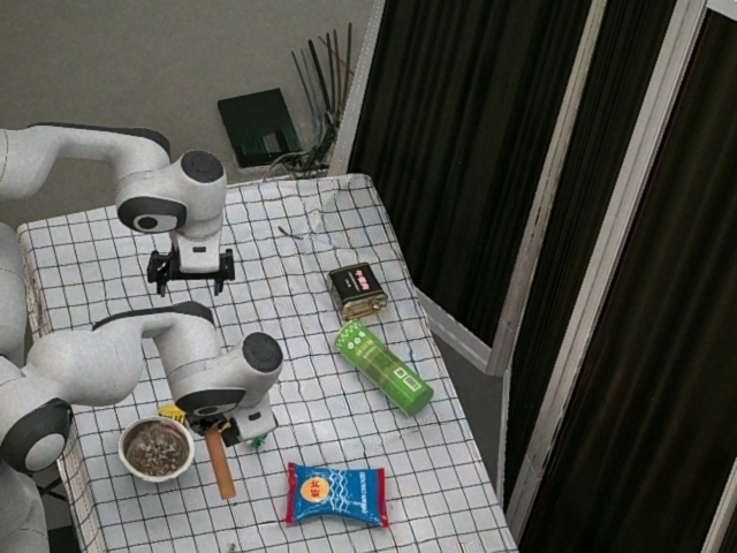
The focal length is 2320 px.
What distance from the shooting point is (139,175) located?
3713 mm

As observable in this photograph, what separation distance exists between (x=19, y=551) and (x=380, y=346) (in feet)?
3.17

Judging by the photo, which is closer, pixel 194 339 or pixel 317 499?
pixel 194 339

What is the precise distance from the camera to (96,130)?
12.271 ft

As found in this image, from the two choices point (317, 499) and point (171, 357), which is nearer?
point (171, 357)

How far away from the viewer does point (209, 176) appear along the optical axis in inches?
145.35

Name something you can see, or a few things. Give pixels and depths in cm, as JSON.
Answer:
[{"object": "bowl", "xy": [161, 431], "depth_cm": 412.5}, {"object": "wooden stick", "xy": [220, 476], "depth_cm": 391.0}, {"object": "green chips can", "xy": [380, 370], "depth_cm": 423.0}]

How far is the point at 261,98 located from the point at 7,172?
197.6cm

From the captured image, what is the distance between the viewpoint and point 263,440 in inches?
163.20

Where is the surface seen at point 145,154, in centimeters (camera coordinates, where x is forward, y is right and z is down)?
(374.0, -35.9, -19.6)

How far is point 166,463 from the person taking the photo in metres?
4.11

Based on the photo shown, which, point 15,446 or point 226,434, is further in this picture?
point 226,434

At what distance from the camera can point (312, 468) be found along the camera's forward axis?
13.468 ft

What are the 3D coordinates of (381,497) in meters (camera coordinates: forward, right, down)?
(4.110, 0.023, 0.390)

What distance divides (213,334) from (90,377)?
0.33 metres

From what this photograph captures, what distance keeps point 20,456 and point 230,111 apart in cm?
230.4

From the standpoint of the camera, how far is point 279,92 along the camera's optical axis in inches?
217.87

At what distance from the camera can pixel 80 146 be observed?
3727 mm
